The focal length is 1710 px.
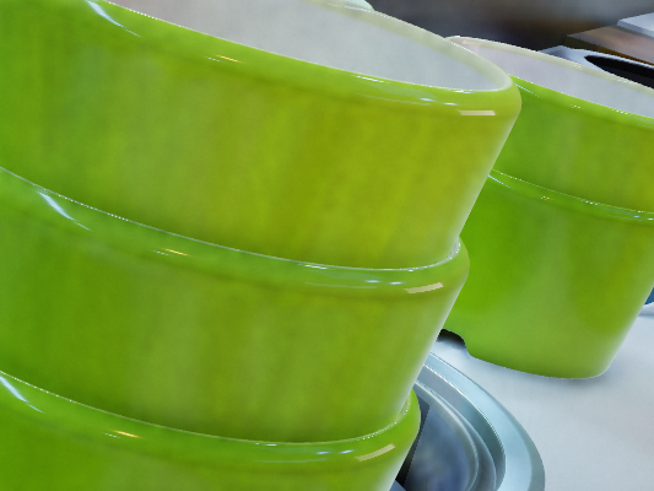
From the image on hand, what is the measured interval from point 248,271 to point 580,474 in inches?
11.01

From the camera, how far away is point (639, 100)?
2.244 ft

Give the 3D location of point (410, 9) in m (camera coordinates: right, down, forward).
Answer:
(0.061, -0.172, 1.247)

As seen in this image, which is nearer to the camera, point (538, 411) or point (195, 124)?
point (195, 124)

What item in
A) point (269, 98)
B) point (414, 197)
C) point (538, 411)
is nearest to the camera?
point (269, 98)

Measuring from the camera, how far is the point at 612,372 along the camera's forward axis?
26.01 inches

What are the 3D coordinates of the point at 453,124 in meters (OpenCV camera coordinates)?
(0.022, -0.021, 0.295)

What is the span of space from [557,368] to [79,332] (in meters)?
0.362

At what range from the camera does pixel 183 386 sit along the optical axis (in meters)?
0.293

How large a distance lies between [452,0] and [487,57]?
2.246 feet

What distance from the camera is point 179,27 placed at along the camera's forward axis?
0.277m

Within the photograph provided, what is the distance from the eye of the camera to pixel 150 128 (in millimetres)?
281

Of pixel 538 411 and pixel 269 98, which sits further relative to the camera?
pixel 538 411

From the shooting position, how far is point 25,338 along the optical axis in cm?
29.6

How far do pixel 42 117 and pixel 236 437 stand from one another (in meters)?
0.065

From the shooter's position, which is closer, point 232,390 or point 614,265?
point 232,390

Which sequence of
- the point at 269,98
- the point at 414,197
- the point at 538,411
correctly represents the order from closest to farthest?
the point at 269,98
the point at 414,197
the point at 538,411

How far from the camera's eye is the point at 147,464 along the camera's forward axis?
0.964ft

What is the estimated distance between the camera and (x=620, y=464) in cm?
56.0

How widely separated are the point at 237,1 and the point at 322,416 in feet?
0.368

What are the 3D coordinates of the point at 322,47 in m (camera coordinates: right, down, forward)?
(-0.001, -0.044, 0.377)

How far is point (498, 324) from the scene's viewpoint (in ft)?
2.030
